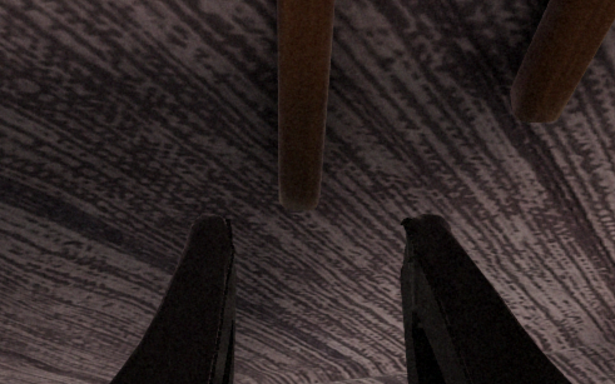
Compare the depth of the spot at pixel (400,16) and the spot at pixel (537,315). Which is farther?
Answer: The spot at pixel (537,315).
The spot at pixel (64,354) is how far from the camera? I need it in inches.
Answer: 10.5 in.
Would you say the spot at pixel (600,349) lies more than 27 in from where the camera is? (Y/N)
Answer: N.
What's the distance to the spot at pixel (227,300) from the camera position? I need it in inches.
Answer: 4.4 in.
Quick one: depth of the spot at pixel (63,95)? I need it in inches.
Answer: 5.5 in.
the spot at pixel (440,209) further than 20 in from cam
(Y/N)
Answer: N.
Taking depth into account, what's the distance between the spot at pixel (400,16) and the spot at pixel (64,354)? I need it in inches.
Answer: 7.0 in.
